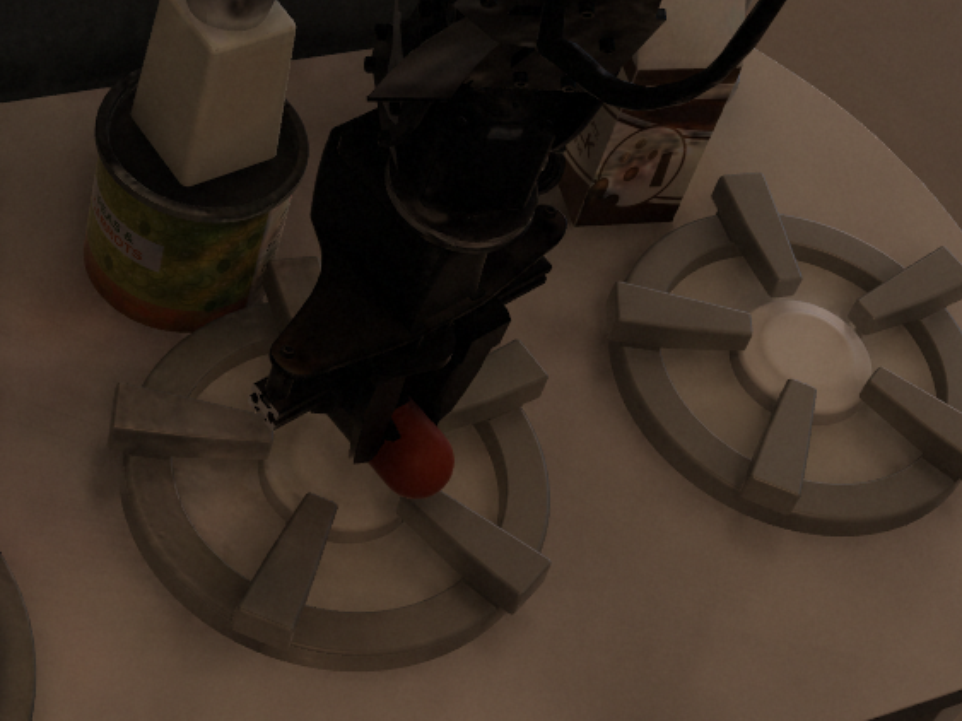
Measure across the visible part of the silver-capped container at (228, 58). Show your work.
Real size ≈ 4.2 cm
Edges: (147, 48), (288, 71)
Size in pixels = √((288 − 147)² + (71 − 48)²) = 143 px
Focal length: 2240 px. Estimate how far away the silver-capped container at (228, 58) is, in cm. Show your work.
Depth = focal length × real size ÷ size in pixels = 2240 × 4.2 ÷ 143 = 65.8 cm
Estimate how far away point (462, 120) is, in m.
0.537
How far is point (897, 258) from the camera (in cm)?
80.9
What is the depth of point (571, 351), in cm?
74.2
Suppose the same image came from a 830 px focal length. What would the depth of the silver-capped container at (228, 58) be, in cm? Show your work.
Depth = focal length × real size ÷ size in pixels = 830 × 4.2 ÷ 143 = 24.4 cm
